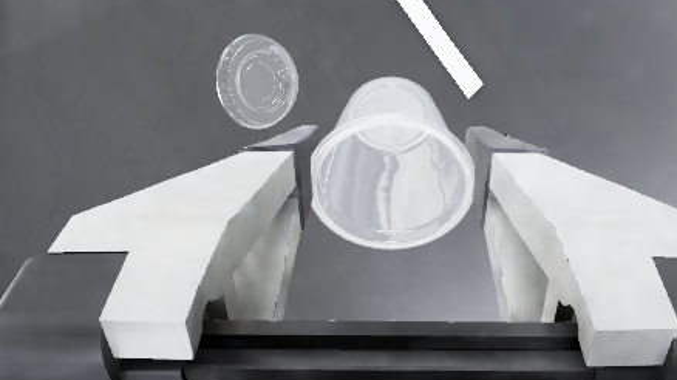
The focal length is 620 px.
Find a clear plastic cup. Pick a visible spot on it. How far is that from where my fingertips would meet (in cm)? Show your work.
Where the fingertips would meet: at (392, 135), depth ~ 16.8 cm
Clear plastic cup: at (407, 162), depth ~ 19.0 cm
Forward = object depth - fingertip depth = 19.0 - 16.8 = 2.2 cm
Right of the fingertips ~ 0.4 cm
Down from the fingertips ~ 0.7 cm
Total distance = sqrt(forward**2 + right**2 + down**2) = sqrt(2.2**2 + 0.4**2 + 0.7**2) = 2.3 cm
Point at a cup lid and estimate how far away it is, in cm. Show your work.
Position in the image: (244, 82)
Opposite edges: (257, 34), (257, 127)
Size in the image = 127 - 34 = 93 px
Actual size ~ 4.7 cm
Distance = focal length * actual size / size in the image = 620 * 4.7 / 93 = 31.3 cm
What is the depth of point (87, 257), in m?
0.088
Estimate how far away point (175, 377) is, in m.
0.084
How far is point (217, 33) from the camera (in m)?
0.326
